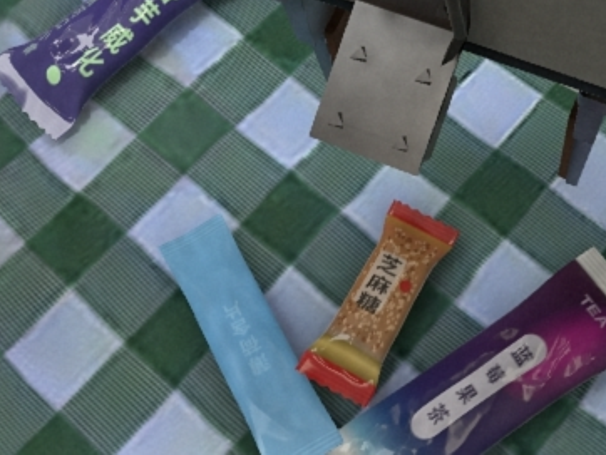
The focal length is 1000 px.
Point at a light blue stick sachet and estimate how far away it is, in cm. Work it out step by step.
Pixel: (228, 316)
Endpoints: (217, 363), (281, 329)
Span in the image = √((281 − 217)² + (363 − 329)²) = 72 px
Physical span ≈ 2.4 cm
Depth = focal length × physical span / span in the image = 1000 × 2.4 / 72 = 33.3 cm
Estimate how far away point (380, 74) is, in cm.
22.8
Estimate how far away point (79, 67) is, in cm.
38.8
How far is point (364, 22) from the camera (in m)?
0.23
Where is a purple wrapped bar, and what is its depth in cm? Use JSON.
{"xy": [77, 54], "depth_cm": 39.1}
